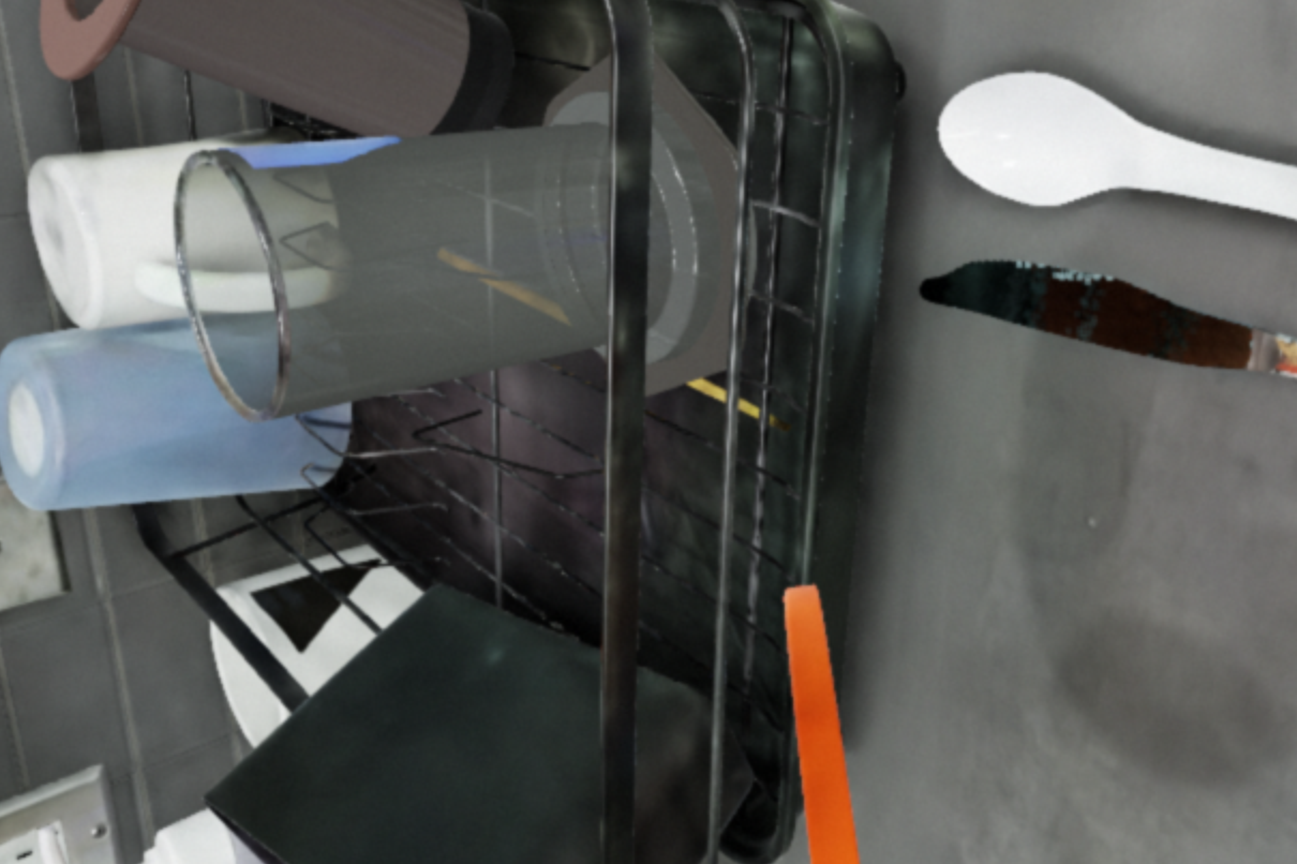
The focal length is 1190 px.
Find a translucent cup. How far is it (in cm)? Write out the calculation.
Location: (494, 288)
Endpoints: (389, 137), (432, 383)
Size in the image = √((432 − 389)² + (383 − 137)²) = 250 px
True size ≈ 6.1 cm
Depth = focal length × true size / size in the image = 1190 × 6.1 / 250 = 29.0 cm
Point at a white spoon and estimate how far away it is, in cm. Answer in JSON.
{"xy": [1034, 127], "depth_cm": 31.3}
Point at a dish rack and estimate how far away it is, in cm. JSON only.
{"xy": [631, 127], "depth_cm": 24.2}
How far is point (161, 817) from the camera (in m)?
0.632
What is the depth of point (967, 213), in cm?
34.0
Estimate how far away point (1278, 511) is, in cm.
29.1
